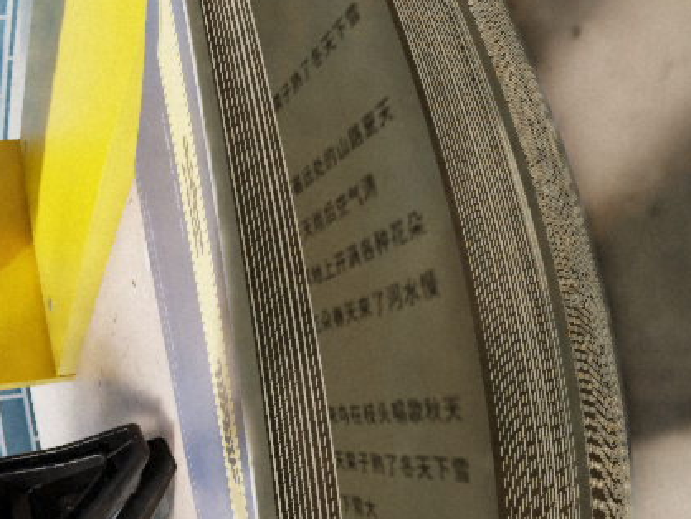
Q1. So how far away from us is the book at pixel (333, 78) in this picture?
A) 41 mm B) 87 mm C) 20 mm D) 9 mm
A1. B

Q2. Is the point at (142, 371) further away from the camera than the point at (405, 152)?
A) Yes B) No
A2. A

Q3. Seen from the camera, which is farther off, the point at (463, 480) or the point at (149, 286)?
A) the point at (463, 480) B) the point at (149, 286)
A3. B

